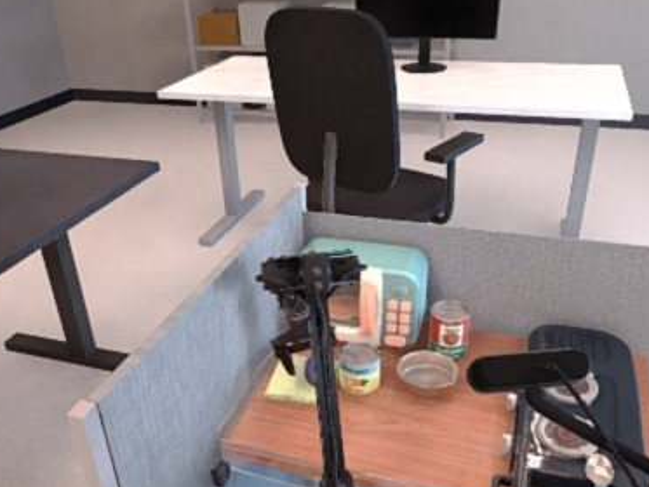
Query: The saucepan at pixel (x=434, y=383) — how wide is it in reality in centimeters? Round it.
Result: 9 cm
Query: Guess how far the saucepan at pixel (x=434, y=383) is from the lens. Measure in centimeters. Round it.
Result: 105 cm
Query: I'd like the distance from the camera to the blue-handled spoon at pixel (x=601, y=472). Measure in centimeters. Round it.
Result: 81 cm
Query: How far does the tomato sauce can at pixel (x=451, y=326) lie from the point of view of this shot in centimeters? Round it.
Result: 106 cm
